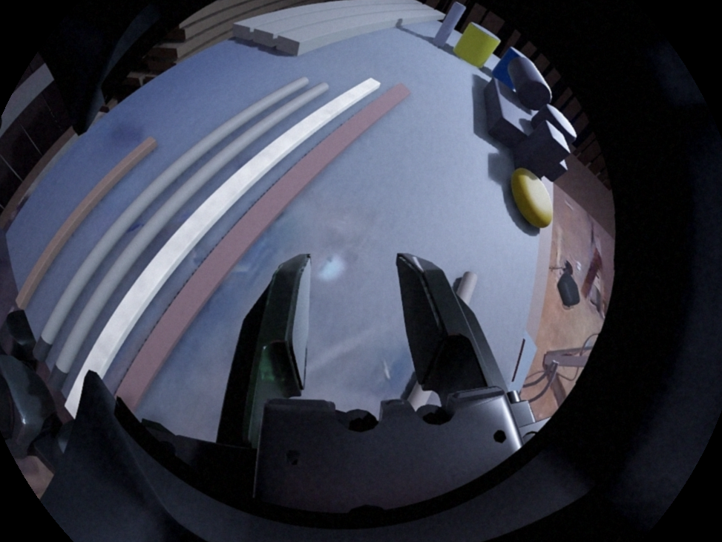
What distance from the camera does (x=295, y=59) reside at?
0.34 metres

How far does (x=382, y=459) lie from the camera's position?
0.03m

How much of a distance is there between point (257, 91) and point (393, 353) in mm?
365

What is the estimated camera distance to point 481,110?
17.63 inches

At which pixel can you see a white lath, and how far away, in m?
(188,240), 0.193 m

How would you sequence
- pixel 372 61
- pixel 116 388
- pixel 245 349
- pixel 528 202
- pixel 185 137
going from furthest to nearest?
pixel 372 61, pixel 528 202, pixel 185 137, pixel 116 388, pixel 245 349

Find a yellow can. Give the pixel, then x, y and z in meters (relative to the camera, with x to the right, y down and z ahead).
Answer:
[473,38], at (0.312, -0.638, 0.496)

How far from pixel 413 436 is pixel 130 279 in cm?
25.7

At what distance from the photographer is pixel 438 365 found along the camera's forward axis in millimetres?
68

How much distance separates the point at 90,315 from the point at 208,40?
1.21m

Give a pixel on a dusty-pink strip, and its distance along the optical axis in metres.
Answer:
(312, 165), 0.259 metres

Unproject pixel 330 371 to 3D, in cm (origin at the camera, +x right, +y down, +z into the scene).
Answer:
(-2.4, 8.1, 20.5)

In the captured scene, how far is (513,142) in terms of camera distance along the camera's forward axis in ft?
1.31

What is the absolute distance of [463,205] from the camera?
1.036 feet

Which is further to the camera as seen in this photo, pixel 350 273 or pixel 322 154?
pixel 322 154

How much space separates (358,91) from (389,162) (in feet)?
0.44

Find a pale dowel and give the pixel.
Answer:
(211, 166)

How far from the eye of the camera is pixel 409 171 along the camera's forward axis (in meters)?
0.31

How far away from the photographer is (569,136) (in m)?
0.34

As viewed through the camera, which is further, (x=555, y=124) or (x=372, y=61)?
(x=372, y=61)

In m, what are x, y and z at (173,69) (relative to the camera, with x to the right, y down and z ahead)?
(-0.302, -0.329, 0.271)

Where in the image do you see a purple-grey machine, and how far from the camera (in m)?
(549,139), 0.312 m
